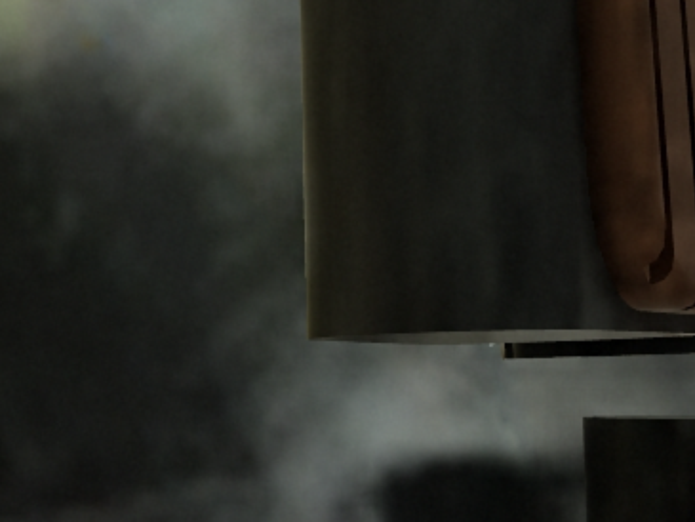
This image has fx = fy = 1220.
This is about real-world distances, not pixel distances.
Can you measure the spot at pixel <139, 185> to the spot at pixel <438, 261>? 4.8 cm
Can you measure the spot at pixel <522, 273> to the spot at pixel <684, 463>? 4.9 cm
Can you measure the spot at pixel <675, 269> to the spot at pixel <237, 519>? 4.6 cm
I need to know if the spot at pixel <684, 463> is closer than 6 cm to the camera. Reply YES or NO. NO
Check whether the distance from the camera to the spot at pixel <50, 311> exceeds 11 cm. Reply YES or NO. NO
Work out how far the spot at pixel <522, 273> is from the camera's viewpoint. 4.3 cm
